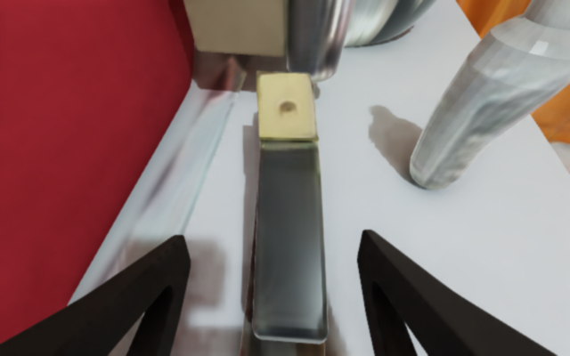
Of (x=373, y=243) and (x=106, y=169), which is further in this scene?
(x=106, y=169)

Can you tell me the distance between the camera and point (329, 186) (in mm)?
158

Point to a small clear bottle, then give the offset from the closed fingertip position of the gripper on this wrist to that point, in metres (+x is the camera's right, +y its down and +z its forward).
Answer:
(500, 71), offset (0.083, -0.062, 0.010)

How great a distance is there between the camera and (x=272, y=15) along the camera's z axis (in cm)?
14.8

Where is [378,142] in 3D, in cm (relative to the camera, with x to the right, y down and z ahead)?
(6.3, -2.4, 17.9)

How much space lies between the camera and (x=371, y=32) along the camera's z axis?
0.765 ft

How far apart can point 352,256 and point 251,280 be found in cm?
5.1

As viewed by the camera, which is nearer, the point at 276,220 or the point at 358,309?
the point at 276,220

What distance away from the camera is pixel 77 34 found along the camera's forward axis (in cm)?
12.0

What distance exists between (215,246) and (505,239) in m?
0.149

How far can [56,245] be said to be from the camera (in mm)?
116

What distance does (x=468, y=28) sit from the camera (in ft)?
0.896

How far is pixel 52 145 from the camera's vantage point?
11.2cm

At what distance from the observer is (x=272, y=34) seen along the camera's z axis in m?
0.156

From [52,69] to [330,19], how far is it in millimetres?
131

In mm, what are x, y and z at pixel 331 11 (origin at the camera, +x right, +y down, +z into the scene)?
(24, -86, 138)

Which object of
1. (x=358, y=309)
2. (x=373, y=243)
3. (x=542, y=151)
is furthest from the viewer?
(x=542, y=151)

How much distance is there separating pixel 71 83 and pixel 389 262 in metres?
0.145
